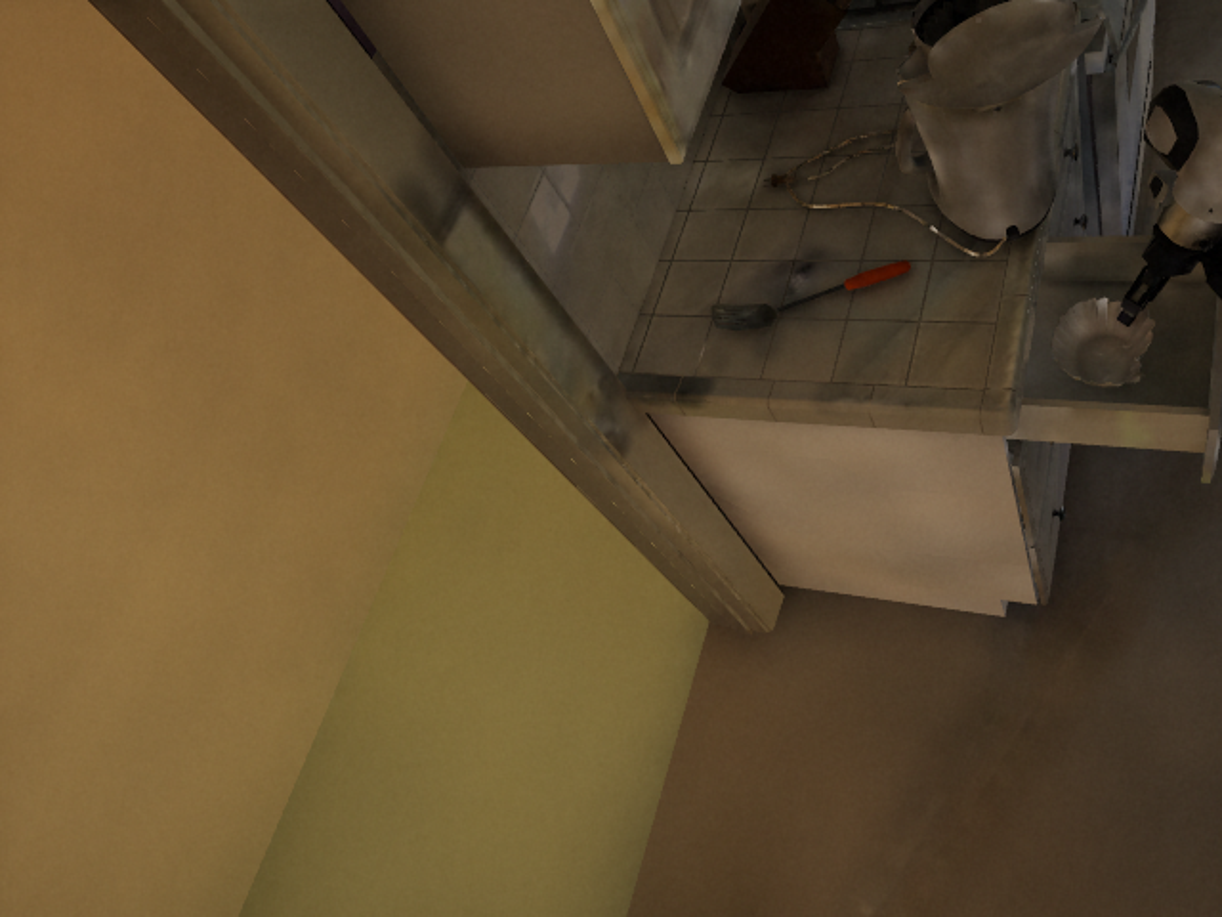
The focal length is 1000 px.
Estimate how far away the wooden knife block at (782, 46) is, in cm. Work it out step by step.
True size ~ 18.9 cm
Edge pixels: (733, 46), (838, 46)
Apparent size = 838 - 733 = 105 px
Distance = focal length * true size / apparent size = 1000 * 18.9 / 105 = 180.0 cm
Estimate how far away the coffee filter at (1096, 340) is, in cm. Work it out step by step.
True size ~ 13.0 cm
Edge pixels: (1054, 335), (1147, 348)
Apparent size = sqrt((1147 - 1054)**2 + (348 - 335)**2) = 94 px
Distance = focal length * true size / apparent size = 1000 * 13.0 / 94 = 138.3 cm
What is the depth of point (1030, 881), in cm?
190.2
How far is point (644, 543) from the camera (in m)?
1.961
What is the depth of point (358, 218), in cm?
114.2
